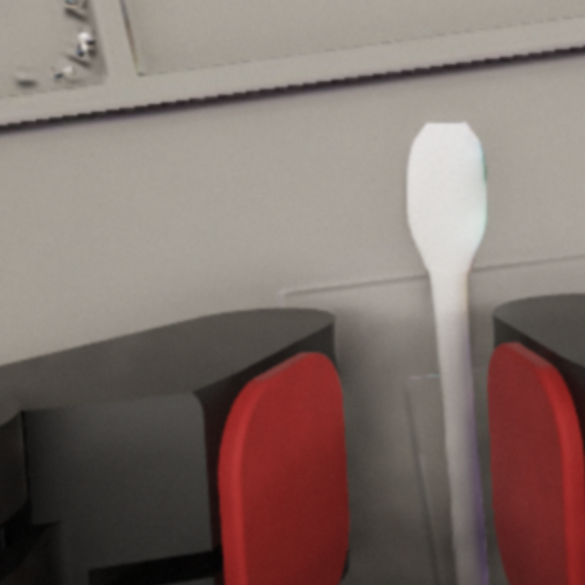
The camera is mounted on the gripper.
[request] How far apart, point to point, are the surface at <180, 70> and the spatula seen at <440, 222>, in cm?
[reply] 5.0 cm
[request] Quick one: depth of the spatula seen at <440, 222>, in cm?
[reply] 14.2 cm
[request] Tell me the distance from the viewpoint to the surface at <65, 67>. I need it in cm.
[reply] 14.6 cm
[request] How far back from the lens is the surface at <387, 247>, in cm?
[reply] 14.8 cm
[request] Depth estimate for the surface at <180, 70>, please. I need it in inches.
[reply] 5.5 in
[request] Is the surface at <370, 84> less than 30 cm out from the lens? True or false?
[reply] True
